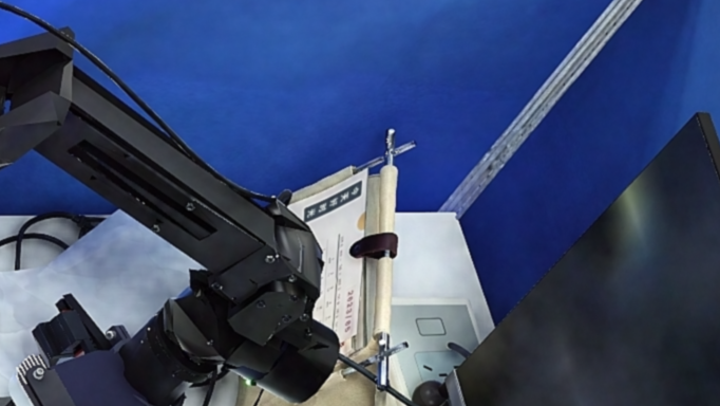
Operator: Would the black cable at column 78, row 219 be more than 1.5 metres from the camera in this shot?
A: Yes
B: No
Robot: A: Yes
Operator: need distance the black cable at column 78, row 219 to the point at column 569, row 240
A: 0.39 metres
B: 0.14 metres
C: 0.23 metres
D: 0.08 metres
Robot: A: 0.39 metres
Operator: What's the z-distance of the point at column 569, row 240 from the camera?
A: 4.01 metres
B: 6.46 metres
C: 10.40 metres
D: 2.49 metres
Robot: D: 2.49 metres
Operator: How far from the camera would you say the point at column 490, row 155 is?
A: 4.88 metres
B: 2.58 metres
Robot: B: 2.58 metres
